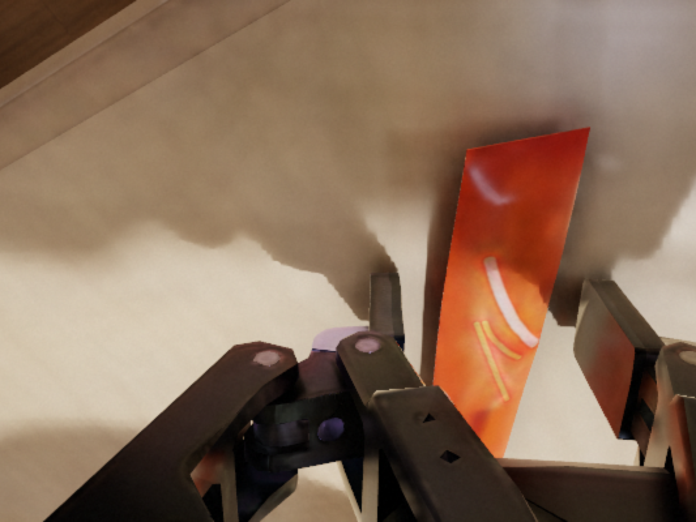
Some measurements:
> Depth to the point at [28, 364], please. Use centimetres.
19.3
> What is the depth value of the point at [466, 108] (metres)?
0.134
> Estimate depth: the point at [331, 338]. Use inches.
5.3
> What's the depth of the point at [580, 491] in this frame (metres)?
0.090
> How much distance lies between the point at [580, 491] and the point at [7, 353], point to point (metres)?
0.166
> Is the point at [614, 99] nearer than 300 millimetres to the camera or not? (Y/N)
Y.
